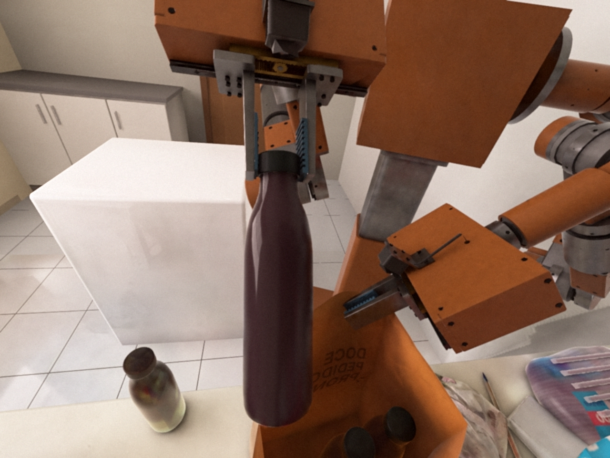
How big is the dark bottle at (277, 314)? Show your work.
Physical span ≈ 16.2 cm
Edges: (277, 171), (277, 427)
Span in the image = 427 - 171 = 256 px
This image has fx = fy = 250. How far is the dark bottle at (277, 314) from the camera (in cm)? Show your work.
Depth = focal length × physical span / span in the image = 250 × 16.2 / 256 = 15.8 cm
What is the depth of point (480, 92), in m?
0.459
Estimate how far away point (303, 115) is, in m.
0.188
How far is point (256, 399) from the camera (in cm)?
15.9
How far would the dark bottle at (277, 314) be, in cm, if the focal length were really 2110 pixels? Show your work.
Depth = focal length × physical span / span in the image = 2110 × 16.2 / 256 = 133.5 cm
